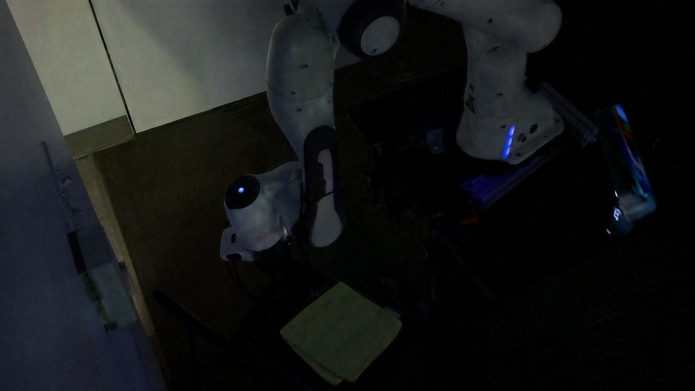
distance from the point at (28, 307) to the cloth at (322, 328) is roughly 133 cm
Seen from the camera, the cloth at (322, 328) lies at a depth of 186 cm.
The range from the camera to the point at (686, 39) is 199 cm.
